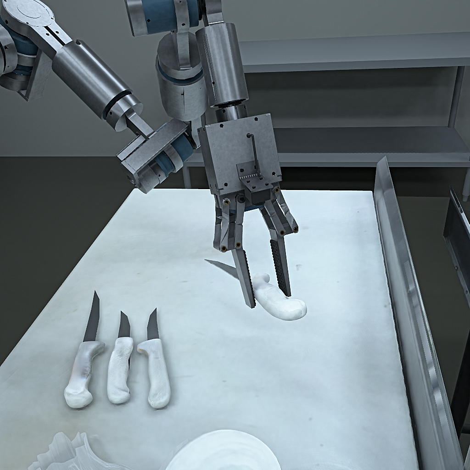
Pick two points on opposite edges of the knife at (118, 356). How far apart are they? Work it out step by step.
Real size ≈ 3.1 cm
Edges: (110, 356), (130, 357)
Size in the image = √((130 − 110)² + (357 − 356)²) = 20 px
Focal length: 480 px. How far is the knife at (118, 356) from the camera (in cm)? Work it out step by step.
Distance = focal length × real size ÷ size in the image = 480 × 3.1 ÷ 20 = 74.4 cm
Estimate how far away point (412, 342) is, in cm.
68.9
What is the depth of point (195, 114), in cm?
71.5
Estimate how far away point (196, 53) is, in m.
0.620
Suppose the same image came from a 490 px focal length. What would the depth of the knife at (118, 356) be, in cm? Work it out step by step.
Distance = focal length × real size ÷ size in the image = 490 × 3.1 ÷ 20 = 76.0 cm
